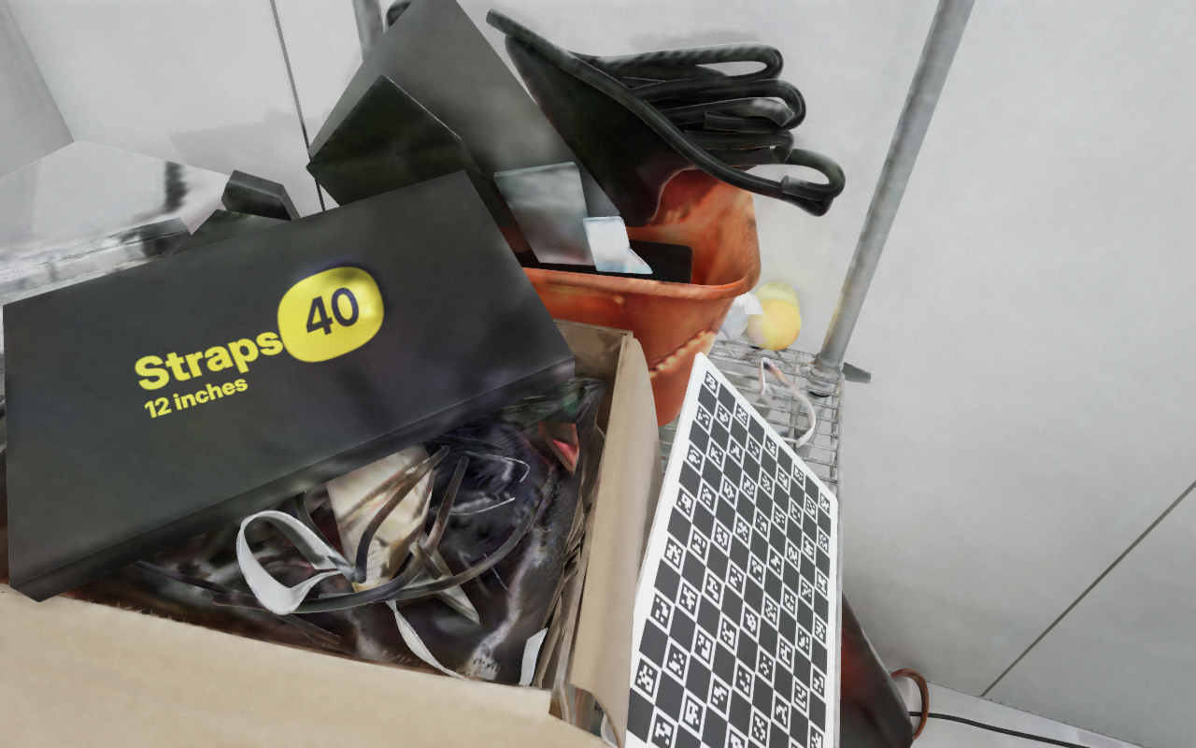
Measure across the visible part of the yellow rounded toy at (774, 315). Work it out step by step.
Physical span: about 7.7 cm
Edges: (774, 282), (774, 350)
Apparent span = 350 - 282 = 68 px
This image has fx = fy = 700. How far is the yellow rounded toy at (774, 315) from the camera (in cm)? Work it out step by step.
Distance from the camera = focal length * physical span / apparent span = 700 * 7.7 / 68 = 79.3 cm
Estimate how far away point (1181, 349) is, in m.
0.718
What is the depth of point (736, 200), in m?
0.656
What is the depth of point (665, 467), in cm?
101.9
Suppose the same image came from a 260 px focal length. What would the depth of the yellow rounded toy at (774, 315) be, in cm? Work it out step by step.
Distance from the camera = focal length * physical span / apparent span = 260 * 7.7 / 68 = 29.4 cm
